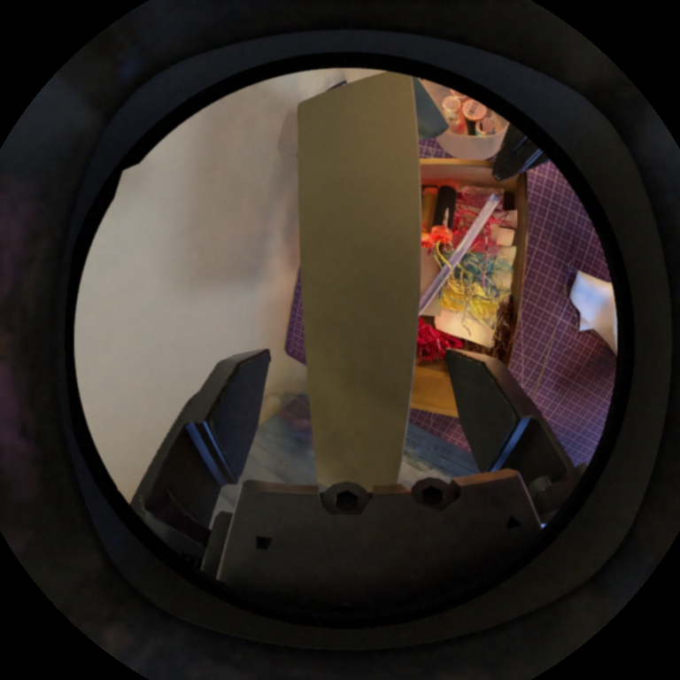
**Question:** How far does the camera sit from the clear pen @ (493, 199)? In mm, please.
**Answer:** around 172 millimeters

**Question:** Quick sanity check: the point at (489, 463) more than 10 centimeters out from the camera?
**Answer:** no

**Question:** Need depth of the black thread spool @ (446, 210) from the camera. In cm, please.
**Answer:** around 19.1 centimeters

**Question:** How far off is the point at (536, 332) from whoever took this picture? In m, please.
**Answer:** around 0.210 meters

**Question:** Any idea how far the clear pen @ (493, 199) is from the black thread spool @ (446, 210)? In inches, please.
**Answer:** around 1.6 inches

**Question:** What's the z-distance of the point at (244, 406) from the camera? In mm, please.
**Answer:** around 79 millimeters

